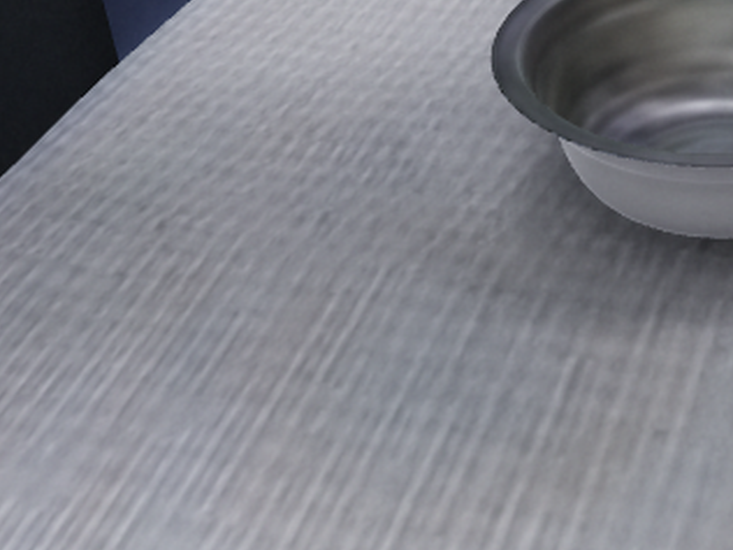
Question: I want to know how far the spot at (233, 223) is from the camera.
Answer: About 48.0 centimeters.

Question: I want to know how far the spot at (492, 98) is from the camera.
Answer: About 52.0 centimeters.

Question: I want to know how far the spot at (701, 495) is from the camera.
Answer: About 36.0 centimeters.

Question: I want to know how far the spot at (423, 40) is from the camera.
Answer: About 56.0 centimeters.

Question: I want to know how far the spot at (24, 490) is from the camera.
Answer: About 39.5 centimeters.

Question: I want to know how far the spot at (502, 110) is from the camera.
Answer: About 51.4 centimeters.

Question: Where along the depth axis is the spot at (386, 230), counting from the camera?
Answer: It's 46.6 centimeters away.

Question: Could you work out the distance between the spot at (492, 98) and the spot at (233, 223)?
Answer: Roughly 10.2 centimeters in a straight line.

